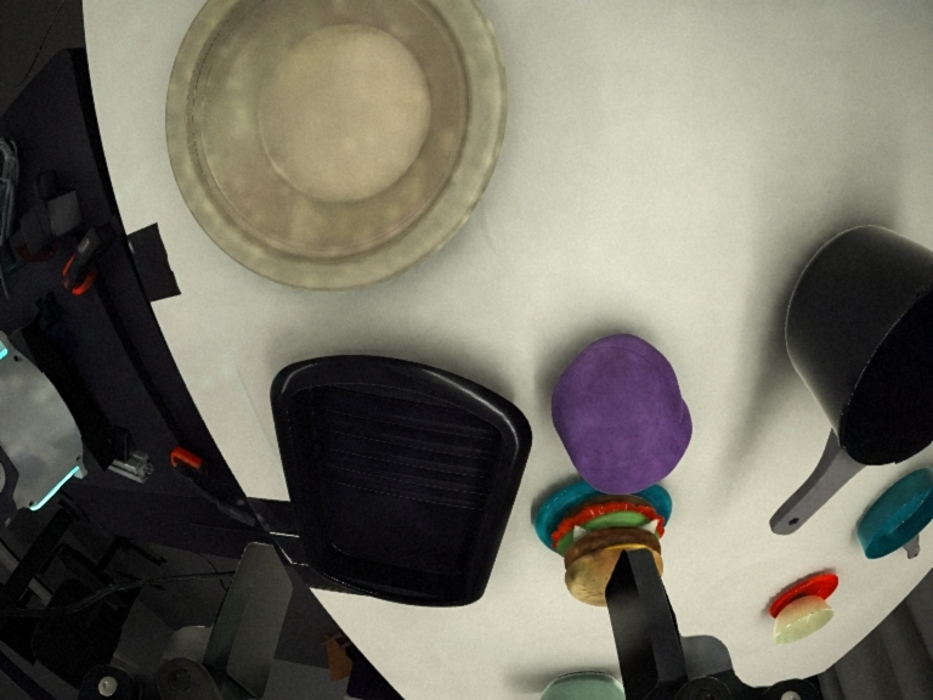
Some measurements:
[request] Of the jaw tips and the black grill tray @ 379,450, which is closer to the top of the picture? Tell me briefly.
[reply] The black grill tray @ 379,450 is closer to the top edge than the jaw tips.
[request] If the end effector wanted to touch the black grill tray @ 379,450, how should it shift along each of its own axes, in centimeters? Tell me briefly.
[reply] Move 5.3 cm left, 9.3 cm down and 14.7 cm forward.
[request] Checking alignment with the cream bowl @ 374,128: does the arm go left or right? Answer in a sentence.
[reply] To center on the cream bowl @ 374,128, the arm must translate left.
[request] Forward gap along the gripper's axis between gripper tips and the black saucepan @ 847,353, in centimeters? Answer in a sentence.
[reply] The remaining forward travel before the fingers are even with the black saucepan @ 847,353 is 5.1 cm.
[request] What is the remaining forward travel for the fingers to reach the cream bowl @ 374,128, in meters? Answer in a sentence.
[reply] Projected onto the approach axis, the distance from the fingertips to the cream bowl @ 374,128 comes to 0.136 m.
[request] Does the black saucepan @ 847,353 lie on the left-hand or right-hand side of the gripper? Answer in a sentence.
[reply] With the gripper as reference, the black saucepan @ 847,353 sits to the right.
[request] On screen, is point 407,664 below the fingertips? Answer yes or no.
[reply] Yes.
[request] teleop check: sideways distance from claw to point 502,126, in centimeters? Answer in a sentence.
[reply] For the fingers to line up with point 502,126, the hand should shift 1.8 cm right.
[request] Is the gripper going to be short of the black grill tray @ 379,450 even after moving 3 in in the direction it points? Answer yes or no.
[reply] yes
